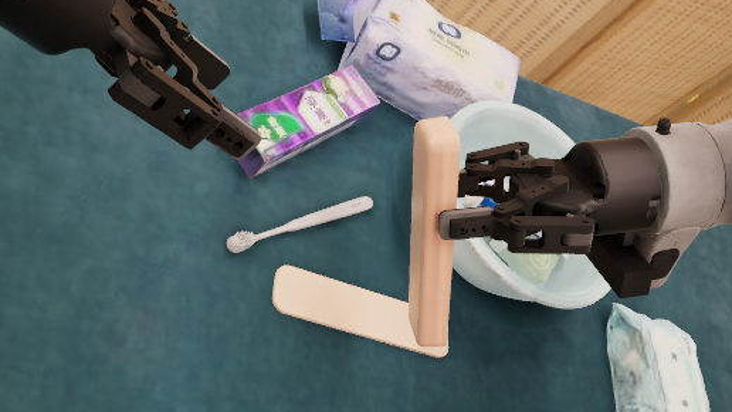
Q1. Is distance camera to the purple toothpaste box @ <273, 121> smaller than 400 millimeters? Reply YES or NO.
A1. NO

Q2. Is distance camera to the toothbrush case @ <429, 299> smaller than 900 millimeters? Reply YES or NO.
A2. YES

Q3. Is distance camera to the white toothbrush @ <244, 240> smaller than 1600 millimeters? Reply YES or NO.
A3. YES

